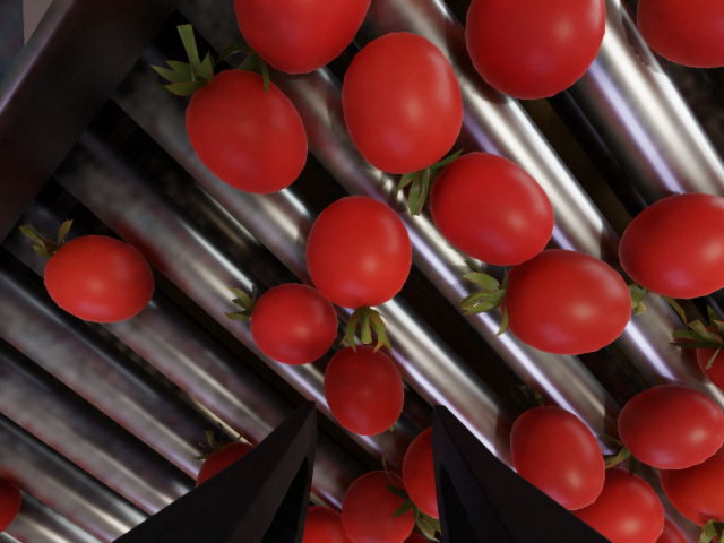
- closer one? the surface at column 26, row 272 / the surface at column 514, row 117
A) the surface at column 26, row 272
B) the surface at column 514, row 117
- B)
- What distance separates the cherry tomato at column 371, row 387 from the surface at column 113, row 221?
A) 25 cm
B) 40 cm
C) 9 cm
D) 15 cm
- C)
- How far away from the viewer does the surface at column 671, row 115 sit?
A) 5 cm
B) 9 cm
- B)
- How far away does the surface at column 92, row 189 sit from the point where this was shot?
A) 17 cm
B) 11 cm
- B)
